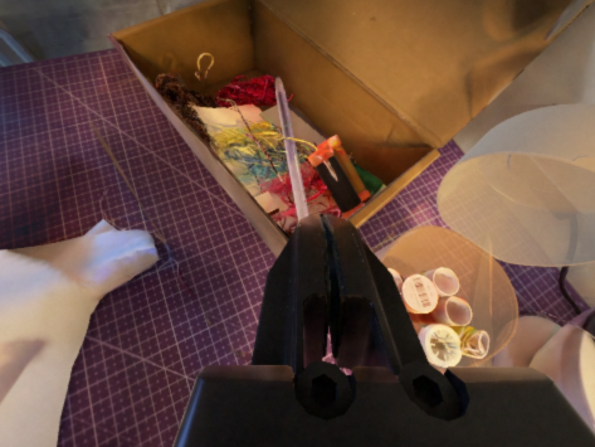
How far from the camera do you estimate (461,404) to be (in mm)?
23

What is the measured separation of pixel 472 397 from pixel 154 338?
0.604 ft

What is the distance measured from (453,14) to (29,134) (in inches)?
12.98

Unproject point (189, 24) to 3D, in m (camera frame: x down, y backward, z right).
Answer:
(-0.153, -0.181, -0.082)

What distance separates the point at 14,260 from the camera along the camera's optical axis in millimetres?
166

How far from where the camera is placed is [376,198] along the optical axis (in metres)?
0.136

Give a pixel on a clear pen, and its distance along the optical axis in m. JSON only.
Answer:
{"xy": [301, 214], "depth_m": 0.165}

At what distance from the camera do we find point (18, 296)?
149 millimetres

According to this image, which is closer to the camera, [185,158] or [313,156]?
[313,156]

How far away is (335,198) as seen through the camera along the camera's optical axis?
17.9 centimetres

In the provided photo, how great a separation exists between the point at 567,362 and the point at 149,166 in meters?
0.292

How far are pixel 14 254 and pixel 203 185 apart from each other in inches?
4.91

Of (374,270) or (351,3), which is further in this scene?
(351,3)

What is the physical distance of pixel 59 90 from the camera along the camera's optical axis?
220mm

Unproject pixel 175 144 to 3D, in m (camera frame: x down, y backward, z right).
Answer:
(-0.070, -0.211, -0.104)

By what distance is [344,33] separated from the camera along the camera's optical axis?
0.169 metres

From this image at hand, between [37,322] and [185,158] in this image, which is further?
[185,158]

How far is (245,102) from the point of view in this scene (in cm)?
21.7
